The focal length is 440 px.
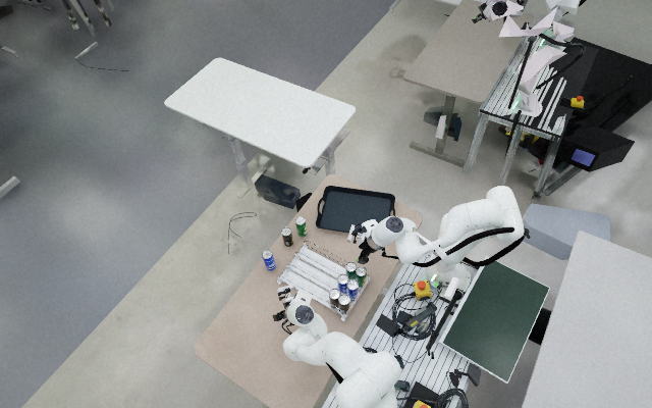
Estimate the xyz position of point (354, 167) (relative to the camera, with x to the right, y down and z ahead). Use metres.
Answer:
(0.241, -0.311, 3.751)

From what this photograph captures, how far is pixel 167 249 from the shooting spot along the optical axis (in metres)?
3.37

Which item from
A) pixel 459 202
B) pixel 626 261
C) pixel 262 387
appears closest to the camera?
pixel 262 387

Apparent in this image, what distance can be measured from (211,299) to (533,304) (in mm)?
2078

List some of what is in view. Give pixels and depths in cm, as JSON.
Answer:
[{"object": "dark grey handheld controller", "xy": [412, 321], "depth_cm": 209.0}, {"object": "white can dispenser rack", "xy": [328, 278], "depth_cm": 212.8}, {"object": "dark green rectangular panel", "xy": [480, 315], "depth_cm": 208.2}]

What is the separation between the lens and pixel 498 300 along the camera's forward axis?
2120 mm

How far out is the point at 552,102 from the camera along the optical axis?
2.99m

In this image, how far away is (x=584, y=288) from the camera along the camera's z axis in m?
2.09

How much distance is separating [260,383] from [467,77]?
7.977 feet

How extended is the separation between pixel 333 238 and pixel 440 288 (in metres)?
0.59

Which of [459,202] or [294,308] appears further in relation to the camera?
[459,202]

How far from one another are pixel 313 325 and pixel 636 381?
4.599 ft

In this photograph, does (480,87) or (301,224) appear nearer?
(301,224)

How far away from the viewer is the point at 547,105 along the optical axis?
2974mm

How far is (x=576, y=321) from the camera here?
2.00 meters

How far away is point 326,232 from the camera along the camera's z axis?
2296 mm

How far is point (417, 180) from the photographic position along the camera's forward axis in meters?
3.63

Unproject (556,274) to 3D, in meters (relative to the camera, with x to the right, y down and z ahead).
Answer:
(1.617, 0.496, 3.060)
